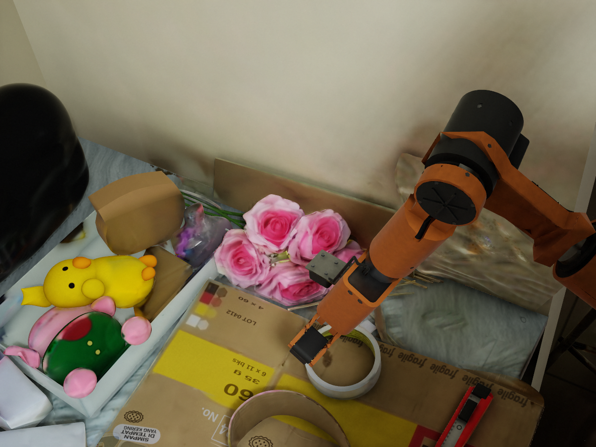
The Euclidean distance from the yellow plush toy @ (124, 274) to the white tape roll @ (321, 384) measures 29.2 centimetres.
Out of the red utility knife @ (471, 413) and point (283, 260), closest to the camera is the red utility knife @ (471, 413).
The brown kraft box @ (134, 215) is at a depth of 111.4 centimetres.
